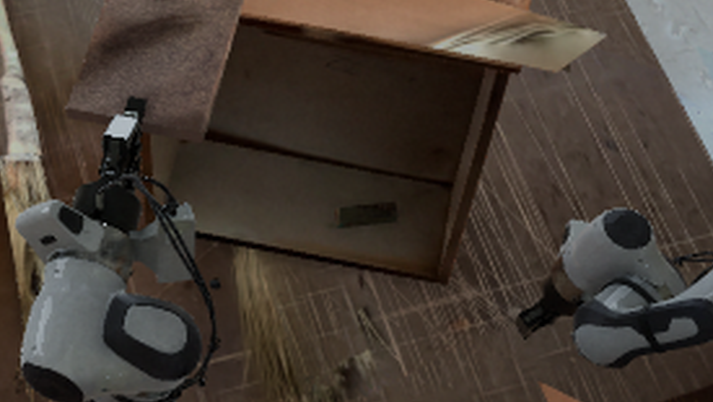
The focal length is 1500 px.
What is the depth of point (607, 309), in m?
2.005
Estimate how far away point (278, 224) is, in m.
2.448
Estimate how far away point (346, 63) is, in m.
2.285
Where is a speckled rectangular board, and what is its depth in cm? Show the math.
Pixel: (187, 58)
Edge pixels: (92, 36), (222, 73)
Size in pixels = sqrt((222 - 92)^2 + (73 - 36)^2) = 135 px
Actual size ≈ 16.1 cm
Depth = focal length * actual size / size in pixels = 1500 * 16.1 / 135 = 178.9 cm
